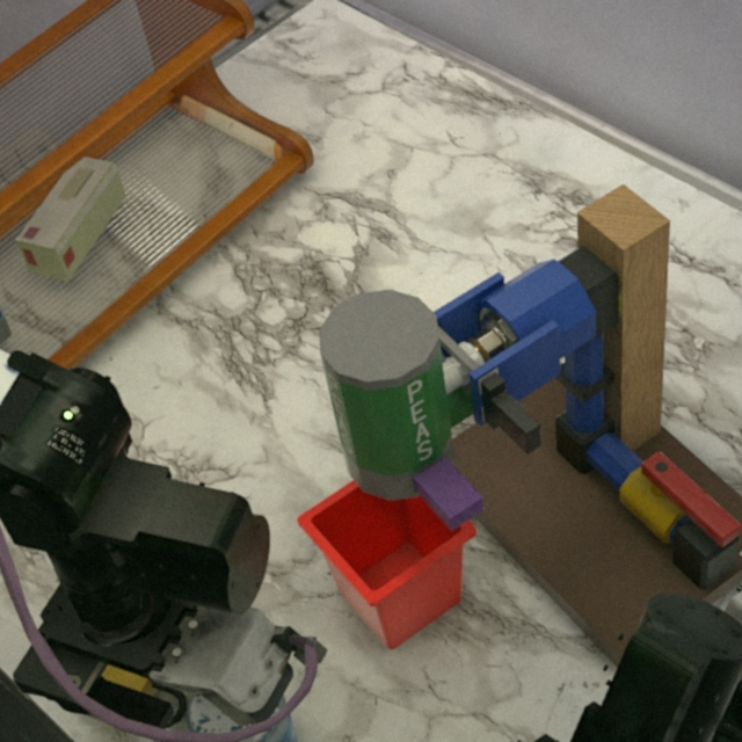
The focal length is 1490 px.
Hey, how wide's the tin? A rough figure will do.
~7 cm
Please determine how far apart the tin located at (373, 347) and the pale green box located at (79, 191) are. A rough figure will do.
~52 cm
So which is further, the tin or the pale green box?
The pale green box
